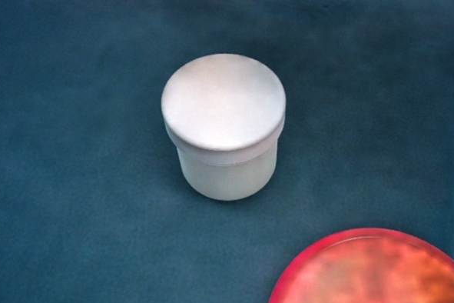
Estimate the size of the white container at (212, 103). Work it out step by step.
True span ≈ 6.7 cm
Edges: (223, 53), (223, 200)
Apparent span = 200 - 53 = 147 px
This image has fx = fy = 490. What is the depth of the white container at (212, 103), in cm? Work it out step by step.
Distance = focal length · true span / apparent span = 490 · 6.7 / 147 = 22.3 cm
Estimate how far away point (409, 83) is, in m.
0.283
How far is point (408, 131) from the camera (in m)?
0.264
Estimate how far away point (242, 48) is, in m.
0.292
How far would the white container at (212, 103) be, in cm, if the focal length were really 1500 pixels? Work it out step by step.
Distance = focal length · true span / apparent span = 1500 · 6.7 / 147 = 68.4 cm
